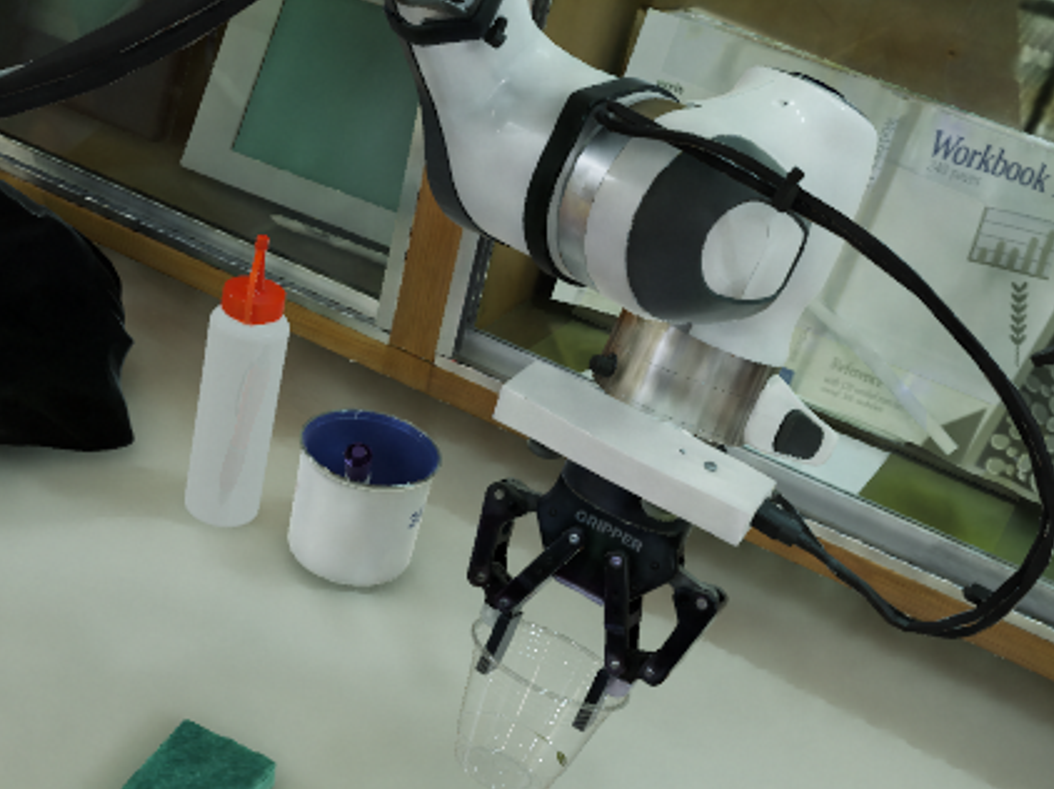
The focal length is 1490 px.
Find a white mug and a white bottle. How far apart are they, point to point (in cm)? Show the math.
White mug: pixel (378, 538), depth ≈ 98.5 cm
White bottle: pixel (226, 435), depth ≈ 99.8 cm
Gap across the image ≈ 12.3 cm
Depth gap = 99.8 - 98.5 = 1.3 cm
Straight-line distance = sqrt(gap across the image^2 + depth gap^2) = sqrt(12.3^2 + 1.3^2) = 12.4 cm
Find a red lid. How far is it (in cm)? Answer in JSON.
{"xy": [241, 295], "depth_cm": 96.0}
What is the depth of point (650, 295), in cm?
66.0
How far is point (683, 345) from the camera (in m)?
0.732
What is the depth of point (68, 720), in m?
0.853
